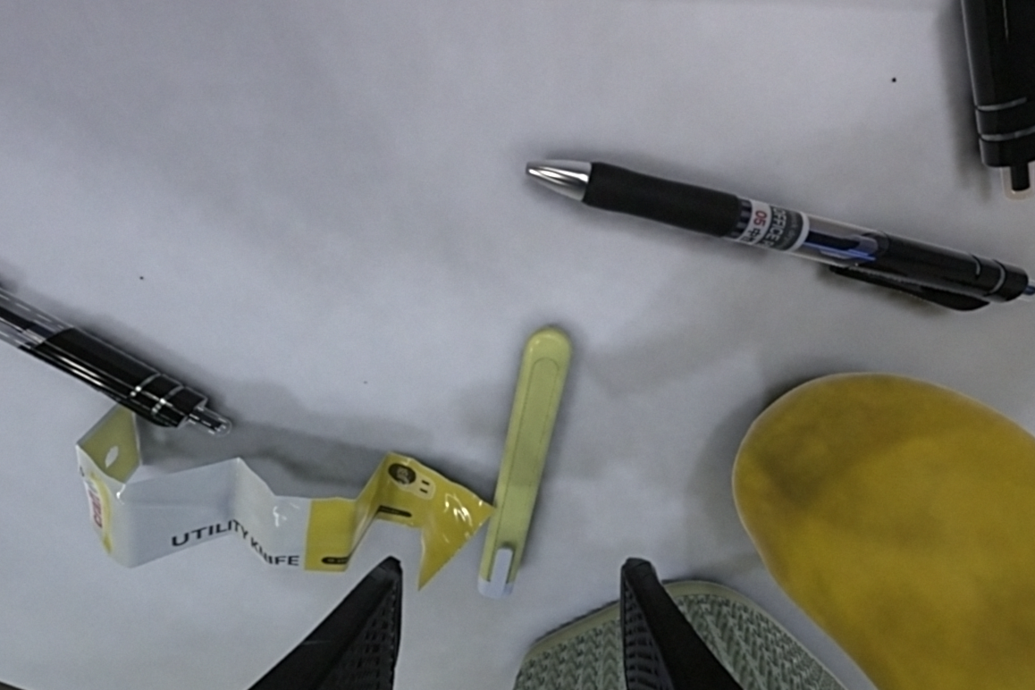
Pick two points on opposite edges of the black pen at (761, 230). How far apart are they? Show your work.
Actual span ≈ 14.1 cm
Edges: (525, 170), (1034, 300)
Span in the image = √((1034 − 525)² + (300 − 170)²) = 525 px
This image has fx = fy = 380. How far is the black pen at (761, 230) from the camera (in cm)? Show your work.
Depth = focal length × actual span / span in the image = 380 × 14.1 / 525 = 10.2 cm
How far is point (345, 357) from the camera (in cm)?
12.7
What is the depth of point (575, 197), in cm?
9.6
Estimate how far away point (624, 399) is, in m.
0.133
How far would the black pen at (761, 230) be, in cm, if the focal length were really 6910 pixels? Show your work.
Depth = focal length × actual span / span in the image = 6910 × 14.1 / 525 = 185.6 cm
